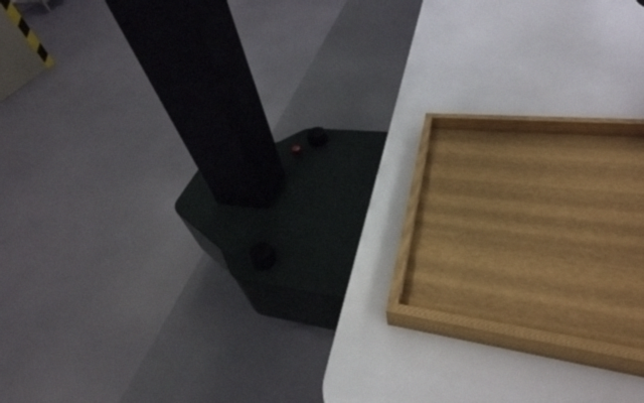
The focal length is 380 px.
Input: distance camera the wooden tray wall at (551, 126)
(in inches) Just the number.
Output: 16.4
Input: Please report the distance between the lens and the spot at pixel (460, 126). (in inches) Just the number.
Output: 17.7
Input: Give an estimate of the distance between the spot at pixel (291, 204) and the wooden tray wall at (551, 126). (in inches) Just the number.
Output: 29.9
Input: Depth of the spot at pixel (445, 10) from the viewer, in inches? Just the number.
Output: 27.1
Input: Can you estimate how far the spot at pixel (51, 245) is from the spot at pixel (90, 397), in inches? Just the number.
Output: 29.6
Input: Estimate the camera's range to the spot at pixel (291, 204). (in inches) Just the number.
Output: 42.9
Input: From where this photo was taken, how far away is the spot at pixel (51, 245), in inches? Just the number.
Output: 62.6
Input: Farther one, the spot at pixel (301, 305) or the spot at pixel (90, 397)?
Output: spot at pixel (90, 397)
